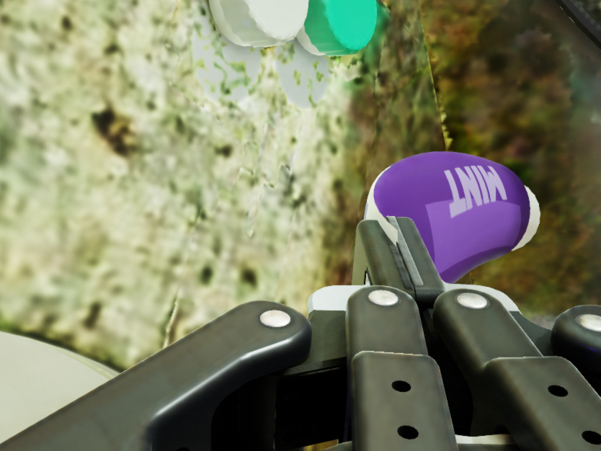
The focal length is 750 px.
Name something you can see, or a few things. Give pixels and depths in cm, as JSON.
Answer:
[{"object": "toothpaste tube", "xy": [455, 225], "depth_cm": 21.0}]

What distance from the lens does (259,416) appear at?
0.121m

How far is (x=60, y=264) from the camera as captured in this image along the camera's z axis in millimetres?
199

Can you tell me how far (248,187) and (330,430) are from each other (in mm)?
137

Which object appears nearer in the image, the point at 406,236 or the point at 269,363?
the point at 269,363

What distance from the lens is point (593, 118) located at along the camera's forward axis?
11.77 inches

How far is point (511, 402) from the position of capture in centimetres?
9.9

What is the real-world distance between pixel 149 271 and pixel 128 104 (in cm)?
5.0

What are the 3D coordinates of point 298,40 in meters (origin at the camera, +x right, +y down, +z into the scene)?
(-0.001, -0.065, 0.264)

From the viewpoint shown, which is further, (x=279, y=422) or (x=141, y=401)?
(x=279, y=422)

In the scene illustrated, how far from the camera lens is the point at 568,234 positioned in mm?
327

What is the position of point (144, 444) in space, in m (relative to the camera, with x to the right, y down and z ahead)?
(-0.019, 0.027, 0.092)

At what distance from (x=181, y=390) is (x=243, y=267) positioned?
150 mm

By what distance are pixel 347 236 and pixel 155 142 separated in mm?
100

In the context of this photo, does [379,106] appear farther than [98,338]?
Yes

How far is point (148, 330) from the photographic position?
0.223 m

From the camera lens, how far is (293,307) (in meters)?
0.272

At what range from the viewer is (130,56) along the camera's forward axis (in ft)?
0.697
